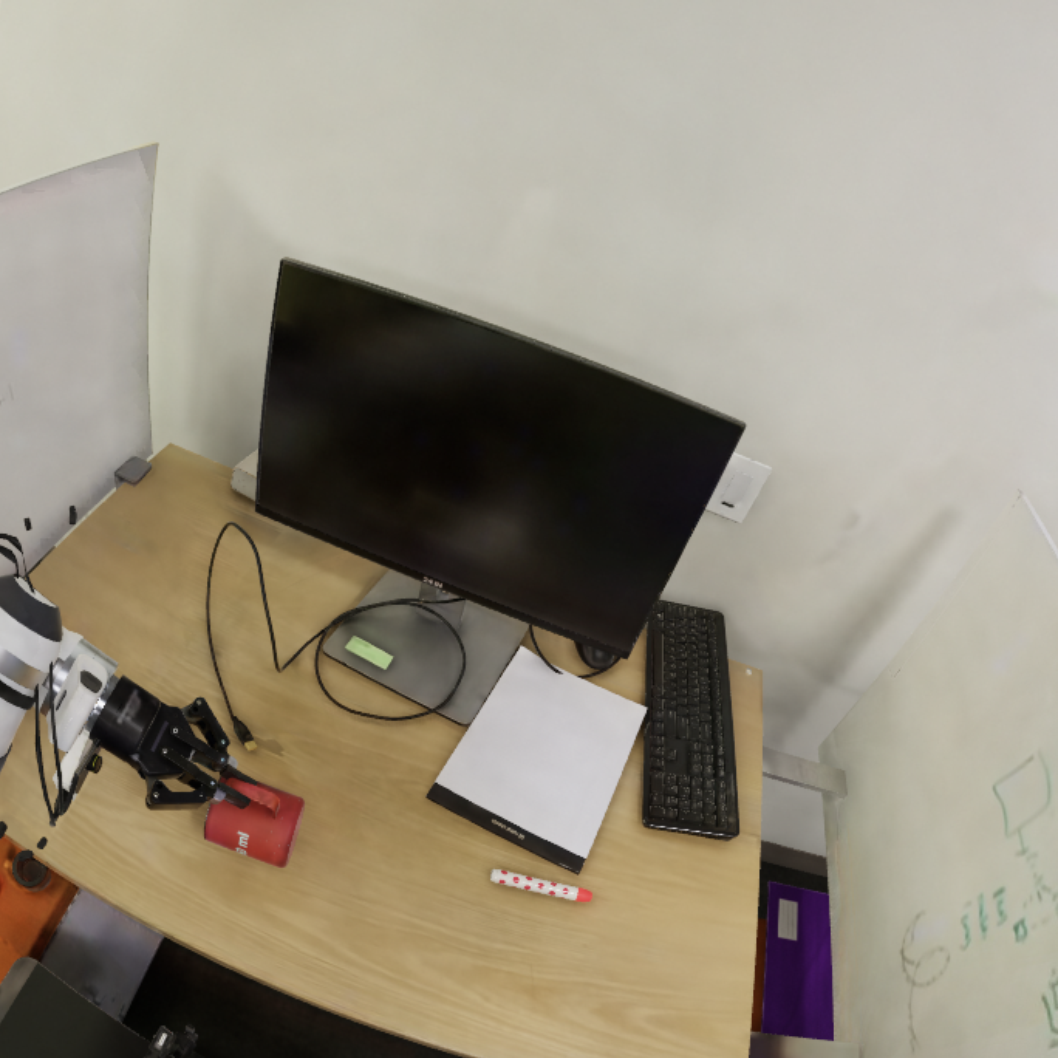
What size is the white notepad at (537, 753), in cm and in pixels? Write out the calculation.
Actual size ≈ 21.3 cm
Opposite edges: (473, 722), (614, 792)
Size in the image = sqrt((614 - 473)^2 + (792 - 722)^2) = 157 px
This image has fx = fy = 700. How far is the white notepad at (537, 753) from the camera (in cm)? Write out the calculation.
Distance = focal length * actual size / size in the image = 700 * 21.3 / 157 = 95.0 cm
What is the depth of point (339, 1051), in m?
1.058
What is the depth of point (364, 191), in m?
0.895
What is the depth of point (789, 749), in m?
1.448
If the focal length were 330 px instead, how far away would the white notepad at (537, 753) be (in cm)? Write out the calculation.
Distance = focal length * actual size / size in the image = 330 * 21.3 / 157 = 44.8 cm
